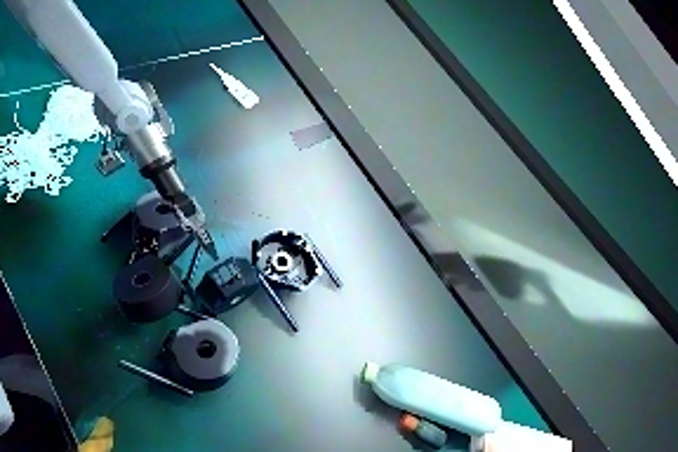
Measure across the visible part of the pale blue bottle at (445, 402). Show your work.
Actual size ~ 25.3 cm
Edge pixels: (375, 376), (498, 423)
Size in the image = sqrt((498 - 375)**2 + (423 - 376)**2) = 132 px
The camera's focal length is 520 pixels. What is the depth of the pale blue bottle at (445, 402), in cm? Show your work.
Distance from the camera = focal length * actual size / size in the image = 520 * 25.3 / 132 = 99.7 cm
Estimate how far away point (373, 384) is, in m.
1.02
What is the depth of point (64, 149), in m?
1.12
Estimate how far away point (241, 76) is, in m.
1.36
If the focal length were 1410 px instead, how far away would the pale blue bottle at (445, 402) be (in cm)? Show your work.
Distance from the camera = focal length * actual size / size in the image = 1410 * 25.3 / 132 = 270.2 cm
